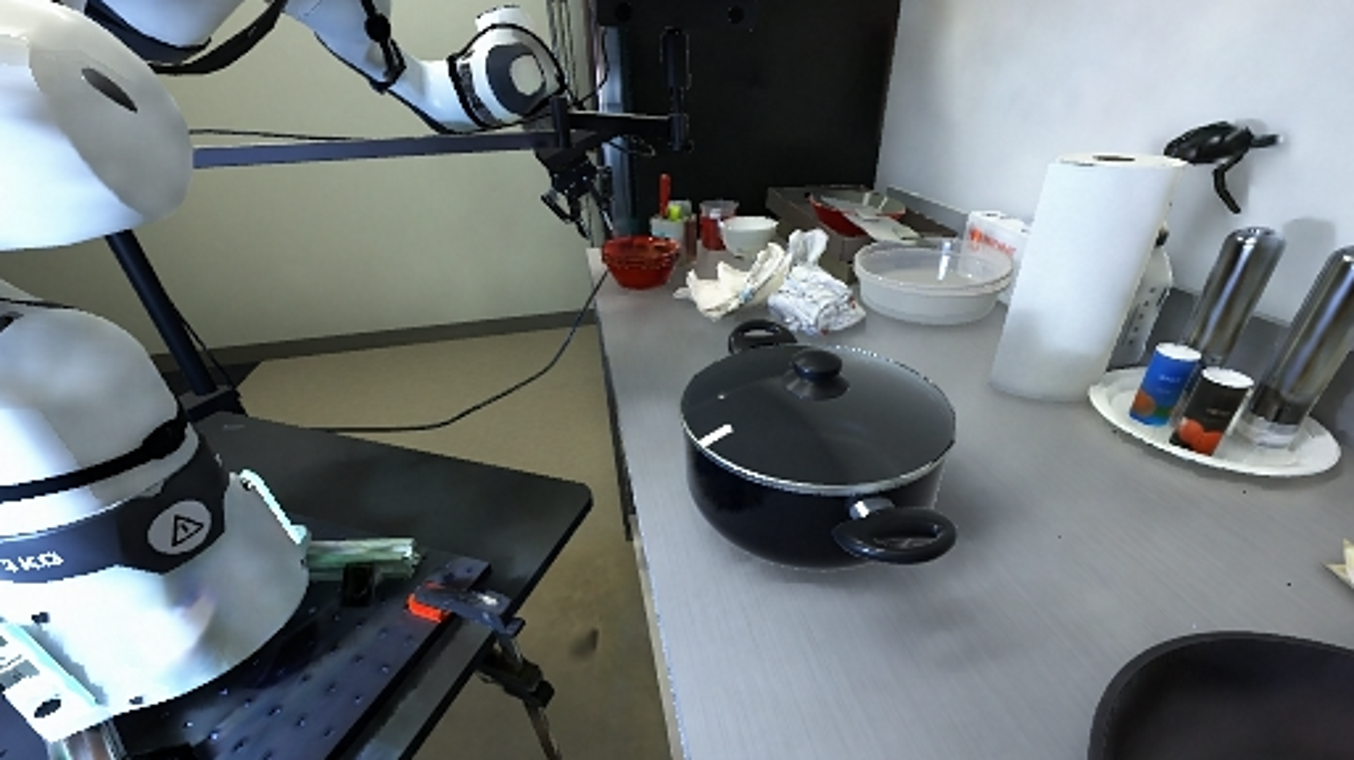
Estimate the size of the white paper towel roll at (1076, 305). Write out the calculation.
Physical size: about 28.9 cm
Edges: (1049, 400), (1120, 153)
Size in the image = sqrt((1120 - 1049)^2 + (400 - 153)^2) = 257 px
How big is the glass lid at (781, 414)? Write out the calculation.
Physical size: about 24.2 cm
Edges: (678, 404), (958, 432)
Size in the image = sqrt((958 - 678)^2 + (432 - 404)^2) = 281 px
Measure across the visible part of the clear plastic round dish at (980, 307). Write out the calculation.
Physical size: about 21.6 cm
Edges: (860, 295), (994, 302)
Size in the image = sqrt((994 - 860)^2 + (302 - 295)^2) = 134 px
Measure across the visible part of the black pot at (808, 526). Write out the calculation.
Physical size: about 21.2 cm
Edges: (691, 495), (952, 521)
Size in the image = sqrt((952 - 691)^2 + (521 - 495)^2) = 262 px
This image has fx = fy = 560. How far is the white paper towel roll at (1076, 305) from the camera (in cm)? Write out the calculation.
Depth = focal length * physical size / size in the image = 560 * 28.9 / 257 = 63.0 cm
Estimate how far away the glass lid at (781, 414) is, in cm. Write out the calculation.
Depth = focal length * physical size / size in the image = 560 * 24.2 / 281 = 48.2 cm
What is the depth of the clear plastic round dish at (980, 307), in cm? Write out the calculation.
Depth = focal length * physical size / size in the image = 560 * 21.6 / 134 = 90.3 cm
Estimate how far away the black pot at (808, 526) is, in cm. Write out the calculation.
Depth = focal length * physical size / size in the image = 560 * 21.2 / 262 = 45.3 cm
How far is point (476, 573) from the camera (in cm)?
51.0
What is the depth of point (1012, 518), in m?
0.543
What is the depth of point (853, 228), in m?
1.208
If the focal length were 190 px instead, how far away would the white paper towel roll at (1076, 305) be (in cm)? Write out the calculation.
Depth = focal length * physical size / size in the image = 190 * 28.9 / 257 = 21.4 cm
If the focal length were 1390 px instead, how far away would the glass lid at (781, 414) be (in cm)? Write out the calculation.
Depth = focal length * physical size / size in the image = 1390 * 24.2 / 281 = 119.7 cm
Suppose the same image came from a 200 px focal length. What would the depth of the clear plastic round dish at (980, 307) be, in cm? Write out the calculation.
Depth = focal length * physical size / size in the image = 200 * 21.6 / 134 = 32.2 cm
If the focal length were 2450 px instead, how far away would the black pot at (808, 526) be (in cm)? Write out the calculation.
Depth = focal length * physical size / size in the image = 2450 * 21.2 / 262 = 198.2 cm
